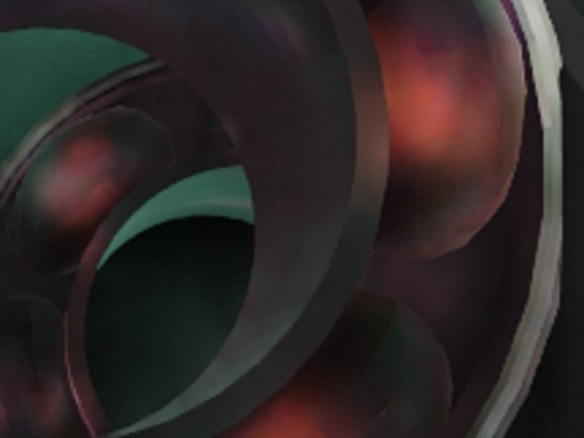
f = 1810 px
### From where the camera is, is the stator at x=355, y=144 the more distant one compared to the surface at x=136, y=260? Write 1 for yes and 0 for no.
0

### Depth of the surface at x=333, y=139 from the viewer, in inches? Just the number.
3.1

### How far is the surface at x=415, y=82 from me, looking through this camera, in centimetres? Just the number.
7.7

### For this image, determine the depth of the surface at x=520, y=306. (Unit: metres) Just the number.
0.079

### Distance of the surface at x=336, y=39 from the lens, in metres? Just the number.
0.074

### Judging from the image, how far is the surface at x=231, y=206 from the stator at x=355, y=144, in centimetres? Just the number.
8.8

